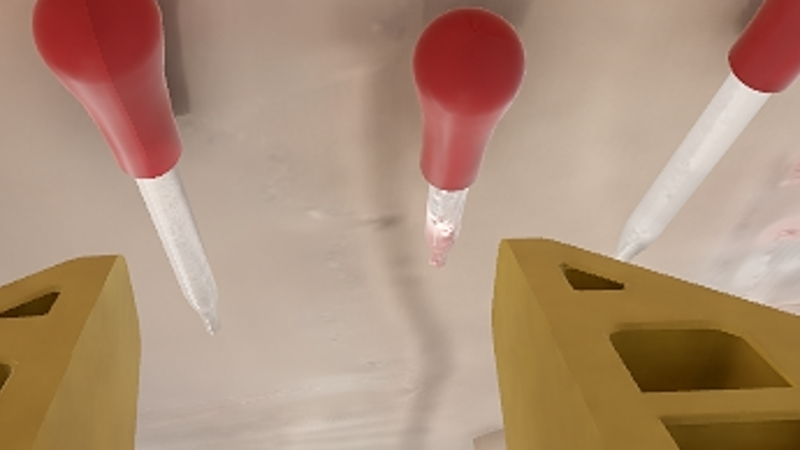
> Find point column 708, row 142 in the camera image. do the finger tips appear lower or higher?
lower
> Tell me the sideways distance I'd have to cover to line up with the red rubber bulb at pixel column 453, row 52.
right: 19 mm
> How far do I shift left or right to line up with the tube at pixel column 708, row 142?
right: 67 mm
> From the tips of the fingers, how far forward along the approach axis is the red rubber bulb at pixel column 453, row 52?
about 32 mm
